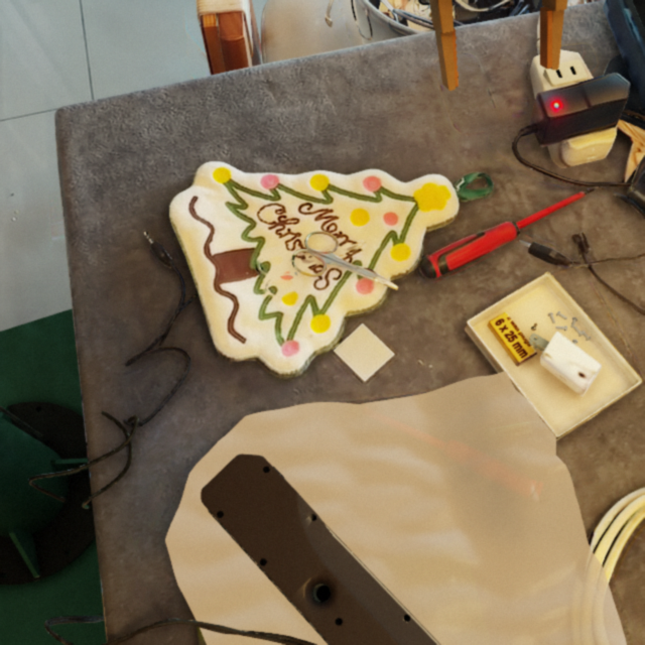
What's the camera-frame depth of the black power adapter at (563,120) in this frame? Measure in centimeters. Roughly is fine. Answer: ~60 centimeters
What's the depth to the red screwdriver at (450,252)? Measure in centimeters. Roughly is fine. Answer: ~61 centimeters
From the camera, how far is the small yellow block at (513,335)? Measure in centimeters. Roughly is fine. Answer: ~59 centimeters
